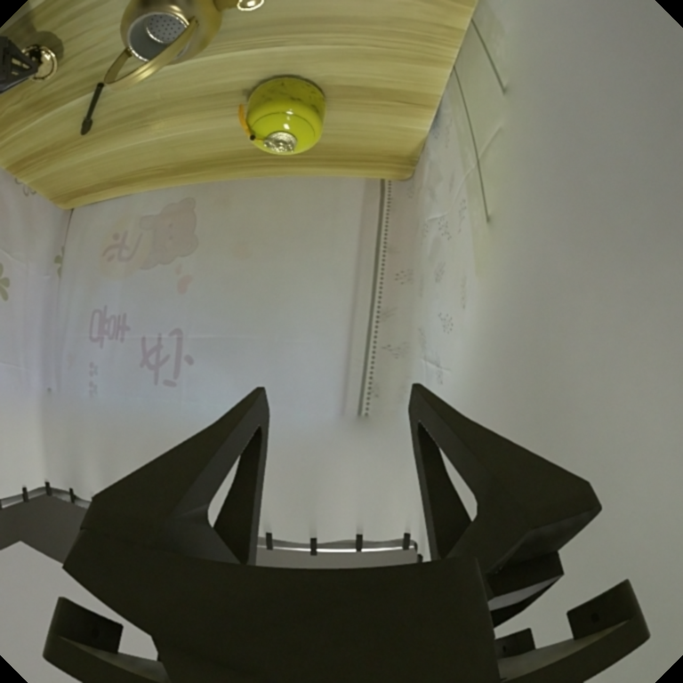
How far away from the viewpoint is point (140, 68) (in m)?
0.182

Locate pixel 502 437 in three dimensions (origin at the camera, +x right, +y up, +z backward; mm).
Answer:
(39, -23, -69)

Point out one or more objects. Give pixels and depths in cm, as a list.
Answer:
- brass teapot [162, 28]: 20.7 cm
- yellow tea caddy lid [290, 128]: 39.3 cm

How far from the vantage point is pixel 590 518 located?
4.3 cm

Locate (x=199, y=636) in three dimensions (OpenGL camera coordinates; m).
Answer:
(-0.020, -0.042, -0.029)

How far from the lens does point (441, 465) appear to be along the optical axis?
3.89 inches

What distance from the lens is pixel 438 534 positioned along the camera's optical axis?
8.5 cm

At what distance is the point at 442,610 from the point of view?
31 millimetres

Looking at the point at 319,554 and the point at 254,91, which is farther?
the point at 319,554

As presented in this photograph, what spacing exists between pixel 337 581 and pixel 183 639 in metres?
0.026

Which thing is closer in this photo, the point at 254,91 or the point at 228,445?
the point at 228,445

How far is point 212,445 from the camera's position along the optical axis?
69 millimetres

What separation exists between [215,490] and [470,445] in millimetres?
59

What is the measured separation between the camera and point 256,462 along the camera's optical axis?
0.099 m

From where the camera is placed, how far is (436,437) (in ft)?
0.287

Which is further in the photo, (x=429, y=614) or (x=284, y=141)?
(x=284, y=141)

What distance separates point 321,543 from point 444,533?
0.638m

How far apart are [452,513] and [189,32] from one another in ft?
1.419
